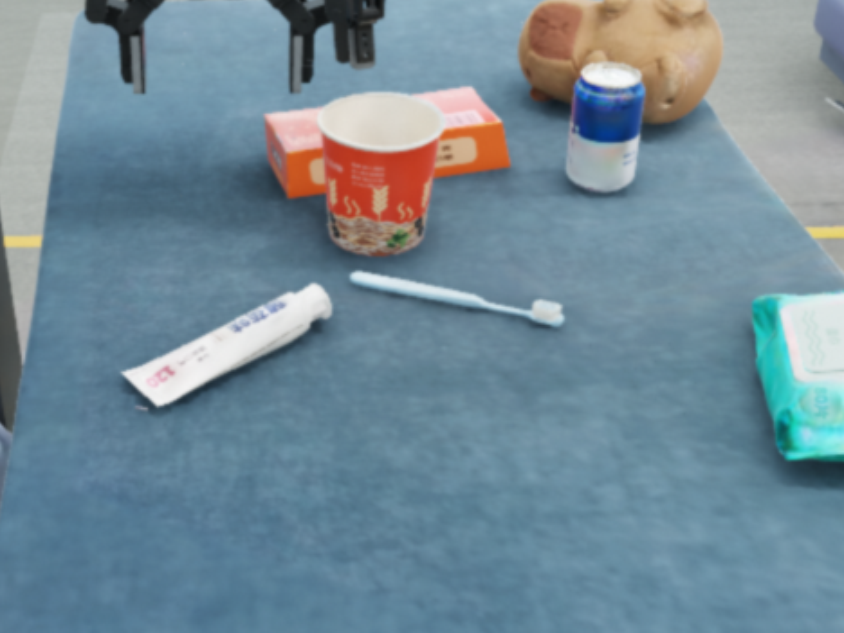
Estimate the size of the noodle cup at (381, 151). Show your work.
Actual size ~ 15.2 cm
Edge pixels: (381, 91), (381, 256)
Size in pixels = 256 - 91 = 165 px
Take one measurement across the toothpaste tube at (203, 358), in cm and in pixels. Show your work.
Actual size ~ 15.1 cm
Edge pixels: (140, 389), (308, 309)
Size in pixels = sqrt((308 - 140)**2 + (389 - 309)**2) = 186 px
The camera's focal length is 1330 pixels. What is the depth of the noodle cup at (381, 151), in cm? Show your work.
Depth = focal length * actual size / size in pixels = 1330 * 15.2 / 165 = 122.5 cm
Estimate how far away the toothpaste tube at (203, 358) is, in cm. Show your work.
Depth = focal length * actual size / size in pixels = 1330 * 15.1 / 186 = 108.0 cm
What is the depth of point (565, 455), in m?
0.958
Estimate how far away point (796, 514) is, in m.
0.902
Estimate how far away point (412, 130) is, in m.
1.218
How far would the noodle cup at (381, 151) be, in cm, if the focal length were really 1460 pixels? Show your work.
Depth = focal length * actual size / size in pixels = 1460 * 15.2 / 165 = 134.5 cm
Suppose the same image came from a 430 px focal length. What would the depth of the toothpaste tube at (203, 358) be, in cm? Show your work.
Depth = focal length * actual size / size in pixels = 430 * 15.1 / 186 = 34.9 cm
